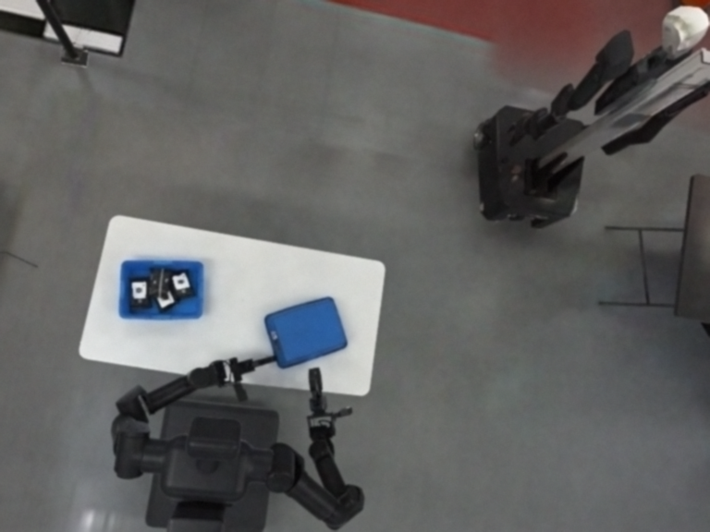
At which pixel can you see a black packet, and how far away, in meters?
(136, 300), 2.215 meters

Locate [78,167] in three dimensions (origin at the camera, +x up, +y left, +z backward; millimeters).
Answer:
(548, 1541, -3025)

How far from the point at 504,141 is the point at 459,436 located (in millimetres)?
1758

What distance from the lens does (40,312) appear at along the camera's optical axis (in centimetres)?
285.9

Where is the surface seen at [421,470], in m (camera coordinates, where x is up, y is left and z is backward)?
(-1.173, -0.379, -3.114)

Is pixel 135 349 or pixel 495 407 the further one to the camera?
pixel 495 407

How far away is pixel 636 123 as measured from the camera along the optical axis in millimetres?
2485

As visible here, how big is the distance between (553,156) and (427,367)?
139.1cm

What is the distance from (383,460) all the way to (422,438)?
26.5cm

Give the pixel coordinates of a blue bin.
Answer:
(297, 335)

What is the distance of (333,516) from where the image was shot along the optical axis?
1735 millimetres

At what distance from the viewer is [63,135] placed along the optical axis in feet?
9.970

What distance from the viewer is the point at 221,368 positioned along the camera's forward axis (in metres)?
2.089

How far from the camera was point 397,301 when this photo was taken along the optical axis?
128.34 inches

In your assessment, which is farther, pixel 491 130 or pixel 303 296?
pixel 491 130

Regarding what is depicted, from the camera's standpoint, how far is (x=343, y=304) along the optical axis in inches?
94.71

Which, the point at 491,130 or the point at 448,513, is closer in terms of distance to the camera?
the point at 448,513

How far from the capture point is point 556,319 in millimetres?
3448

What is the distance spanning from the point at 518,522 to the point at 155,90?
330.3 centimetres
